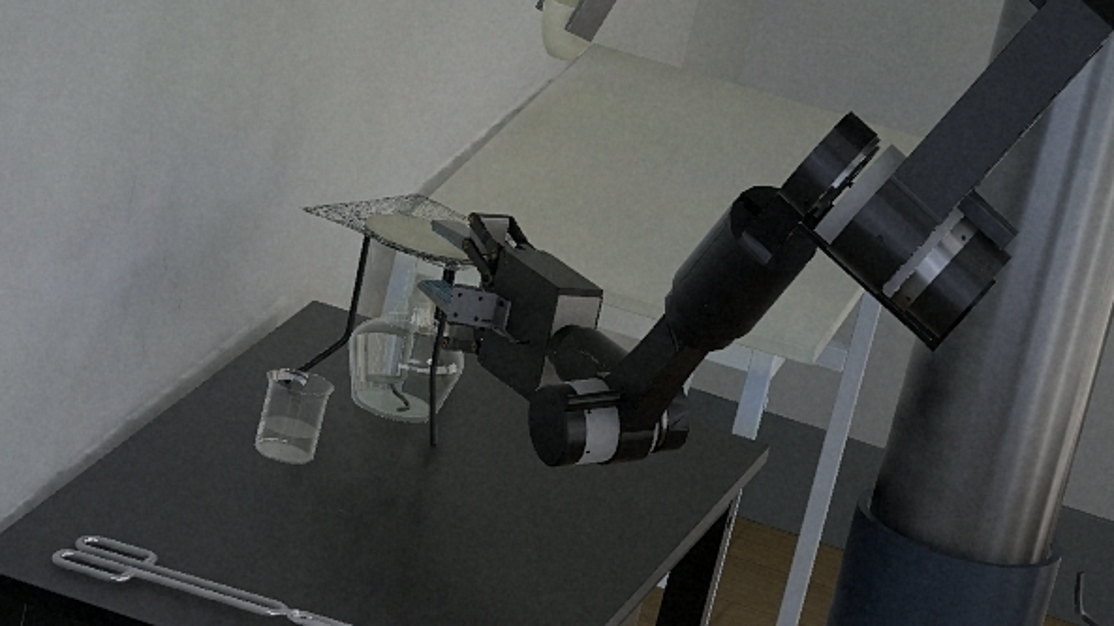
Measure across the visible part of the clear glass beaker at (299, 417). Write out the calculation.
Physical size ≈ 4.5 cm
Edges: (263, 411), (321, 421)
Size in the image = √((321 − 263)² + (421 − 411)²) = 59 px
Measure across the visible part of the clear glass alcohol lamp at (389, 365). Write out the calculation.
Physical size ≈ 7.7 cm
Edges: (384, 416), (395, 319)
Size in the image = √((395 − 384)² + (416 − 319)²) = 98 px
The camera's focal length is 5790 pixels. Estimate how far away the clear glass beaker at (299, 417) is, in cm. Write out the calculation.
Distance from the camera = focal length × physical size / size in the image = 5790 × 4.5 / 59 = 441.6 cm
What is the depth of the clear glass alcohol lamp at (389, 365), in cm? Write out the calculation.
Distance from the camera = focal length × physical size / size in the image = 5790 × 7.7 / 98 = 454.9 cm
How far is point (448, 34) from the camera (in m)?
5.169
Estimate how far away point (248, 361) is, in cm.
463.9
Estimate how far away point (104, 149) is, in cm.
416.6
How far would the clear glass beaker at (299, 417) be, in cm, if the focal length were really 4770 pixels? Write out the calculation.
Distance from the camera = focal length × physical size / size in the image = 4770 × 4.5 / 59 = 363.8 cm
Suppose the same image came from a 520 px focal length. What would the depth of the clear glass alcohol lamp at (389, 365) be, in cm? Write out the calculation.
Distance from the camera = focal length × physical size / size in the image = 520 × 7.7 / 98 = 40.9 cm
